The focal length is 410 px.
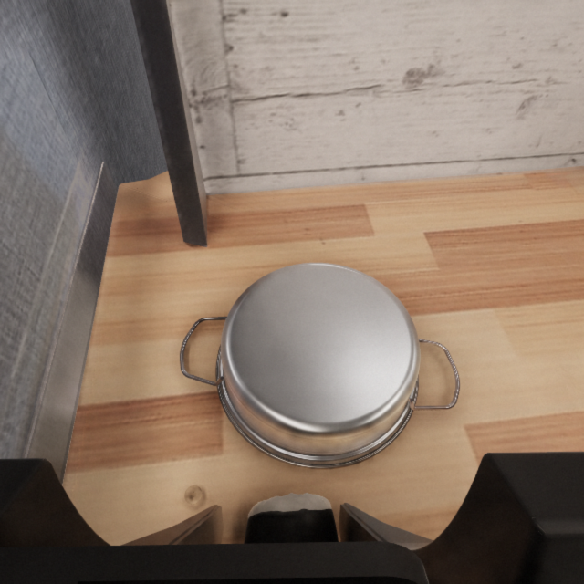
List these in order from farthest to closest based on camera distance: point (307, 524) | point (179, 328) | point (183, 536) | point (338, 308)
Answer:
point (179, 328), point (338, 308), point (307, 524), point (183, 536)

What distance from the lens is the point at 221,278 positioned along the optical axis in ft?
0.770

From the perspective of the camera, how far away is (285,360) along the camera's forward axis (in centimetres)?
17.2

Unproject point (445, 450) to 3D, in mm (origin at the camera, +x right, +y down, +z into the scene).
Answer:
(67, 69, 180)

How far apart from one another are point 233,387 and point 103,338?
85 mm

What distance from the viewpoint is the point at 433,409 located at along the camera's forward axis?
0.186m

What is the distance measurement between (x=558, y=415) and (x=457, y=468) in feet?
0.187

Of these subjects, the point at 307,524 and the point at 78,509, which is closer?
the point at 307,524

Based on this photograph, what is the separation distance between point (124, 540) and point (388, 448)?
0.366 ft

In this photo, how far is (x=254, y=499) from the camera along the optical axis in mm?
167

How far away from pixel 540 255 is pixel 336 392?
0.168 meters

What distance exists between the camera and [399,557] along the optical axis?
0.035 metres

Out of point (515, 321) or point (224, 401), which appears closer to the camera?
point (224, 401)

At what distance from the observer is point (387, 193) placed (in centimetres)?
27.9

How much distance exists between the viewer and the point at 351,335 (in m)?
0.180

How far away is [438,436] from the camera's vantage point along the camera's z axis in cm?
18.3

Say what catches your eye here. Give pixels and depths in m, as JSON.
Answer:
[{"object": "silver metal pot", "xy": [277, 364], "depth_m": 0.171}]

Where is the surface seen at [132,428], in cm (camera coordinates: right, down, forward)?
(-7.1, 6.1, 18.4)
